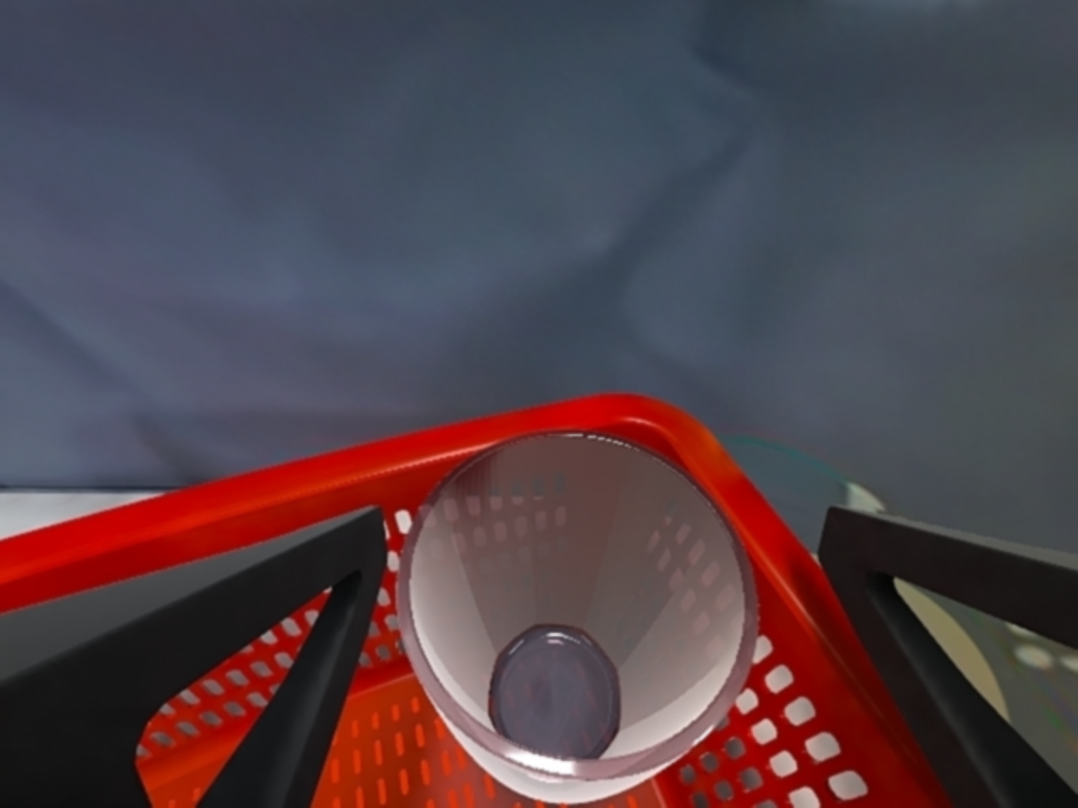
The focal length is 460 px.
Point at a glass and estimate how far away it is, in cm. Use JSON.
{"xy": [549, 559], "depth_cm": 16.5}
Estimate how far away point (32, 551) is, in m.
0.119
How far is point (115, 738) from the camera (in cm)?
4.0
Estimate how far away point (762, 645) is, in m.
0.209
